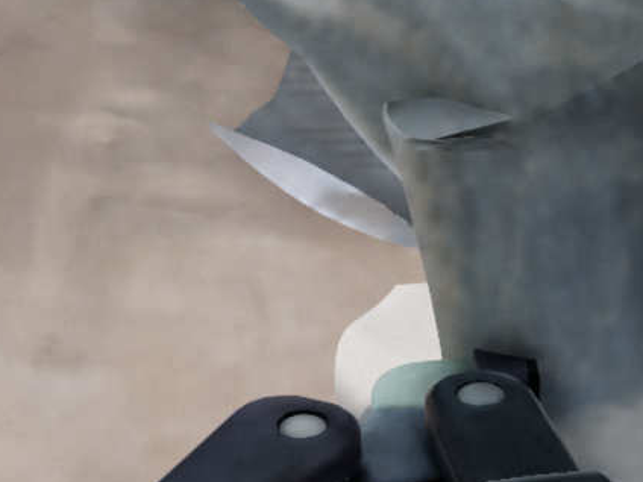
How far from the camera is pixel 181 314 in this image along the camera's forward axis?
294 mm

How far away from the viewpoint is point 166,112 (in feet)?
1.143

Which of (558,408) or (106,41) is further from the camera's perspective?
(106,41)

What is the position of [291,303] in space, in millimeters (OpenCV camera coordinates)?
(-7, 16, 303)

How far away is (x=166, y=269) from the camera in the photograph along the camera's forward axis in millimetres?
302

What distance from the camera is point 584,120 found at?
127 millimetres

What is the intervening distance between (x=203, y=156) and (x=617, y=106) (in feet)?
0.717

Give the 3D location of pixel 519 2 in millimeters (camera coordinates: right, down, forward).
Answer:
(22, -27, 134)

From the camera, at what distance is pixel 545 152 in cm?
12.8

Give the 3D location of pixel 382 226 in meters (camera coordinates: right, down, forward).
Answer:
(0.014, -0.003, 0.274)

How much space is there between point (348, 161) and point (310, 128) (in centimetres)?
1.7

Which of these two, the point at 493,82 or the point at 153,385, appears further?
the point at 153,385

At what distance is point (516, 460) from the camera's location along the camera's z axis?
0.112 meters

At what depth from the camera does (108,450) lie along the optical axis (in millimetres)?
271

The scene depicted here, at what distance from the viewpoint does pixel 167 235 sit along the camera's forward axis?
311 mm

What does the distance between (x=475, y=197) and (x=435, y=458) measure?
0.096 ft

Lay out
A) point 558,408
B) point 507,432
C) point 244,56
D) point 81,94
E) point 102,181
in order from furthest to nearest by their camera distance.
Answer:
point 244,56, point 81,94, point 102,181, point 558,408, point 507,432

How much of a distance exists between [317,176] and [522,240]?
0.150 metres

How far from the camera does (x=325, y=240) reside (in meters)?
0.317

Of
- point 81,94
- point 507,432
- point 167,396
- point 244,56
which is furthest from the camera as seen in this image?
point 244,56

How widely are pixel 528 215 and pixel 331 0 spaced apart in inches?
1.68

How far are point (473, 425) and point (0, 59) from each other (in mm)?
277
